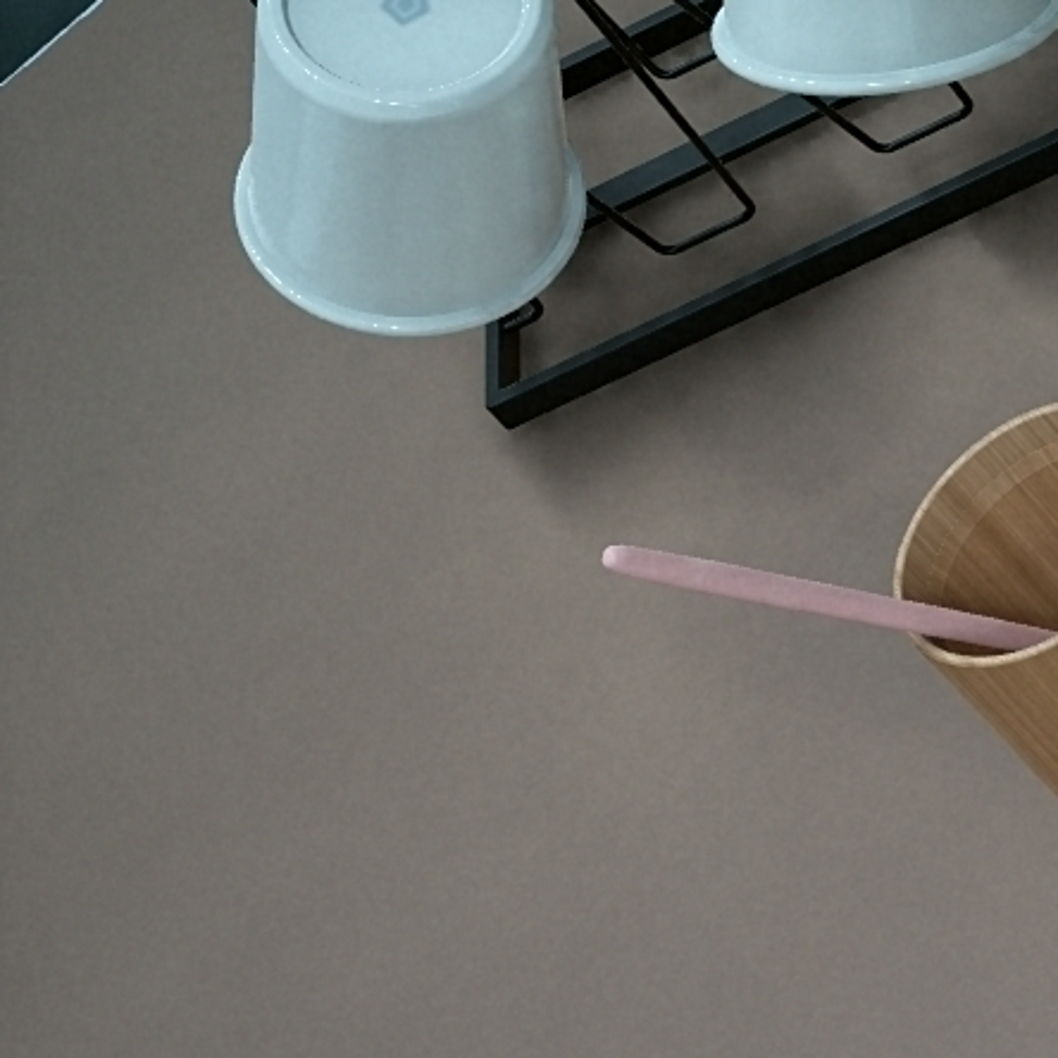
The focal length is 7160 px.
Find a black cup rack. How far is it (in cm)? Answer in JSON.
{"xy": [1004, 175], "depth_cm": 201.4}
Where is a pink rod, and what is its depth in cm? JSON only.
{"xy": [990, 630], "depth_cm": 174.2}
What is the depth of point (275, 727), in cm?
206.5
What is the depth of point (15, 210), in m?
2.289
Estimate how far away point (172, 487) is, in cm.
215.9
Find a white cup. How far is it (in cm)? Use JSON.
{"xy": [363, 163], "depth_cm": 195.9}
